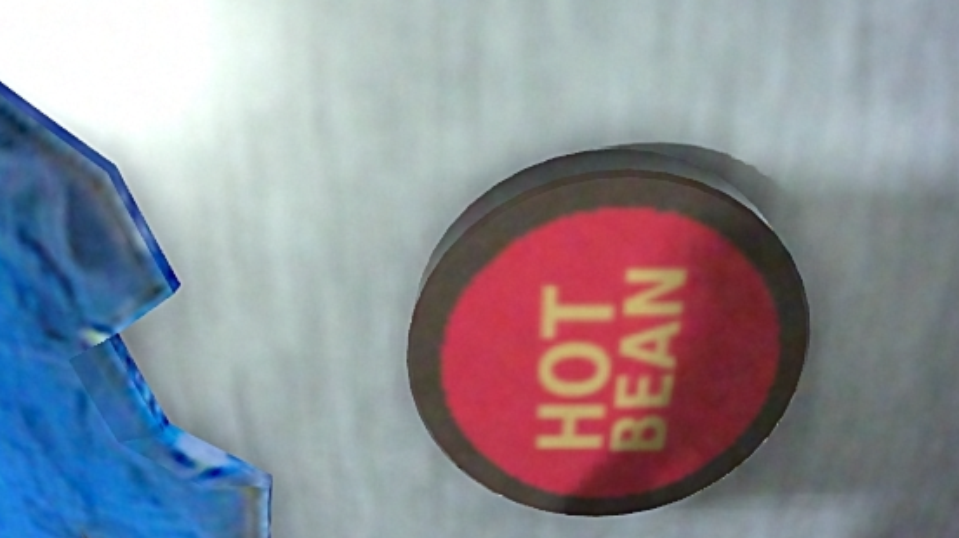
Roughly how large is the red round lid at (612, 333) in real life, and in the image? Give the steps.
Real span ≈ 7.0 cm
Edge pixels: (408, 333), (809, 333)
Span in pixels = 809 - 408 = 401 px
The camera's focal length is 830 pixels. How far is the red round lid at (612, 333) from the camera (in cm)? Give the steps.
Distance from the camera = focal length * real span / span in pixels = 830 * 7.0 / 401 = 14.5 cm
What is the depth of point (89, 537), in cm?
16.3
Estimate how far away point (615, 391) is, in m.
0.14
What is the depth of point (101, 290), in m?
0.14
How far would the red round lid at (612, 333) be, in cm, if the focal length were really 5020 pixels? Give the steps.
Distance from the camera = focal length * real span / span in pixels = 5020 * 7.0 / 401 = 87.6 cm
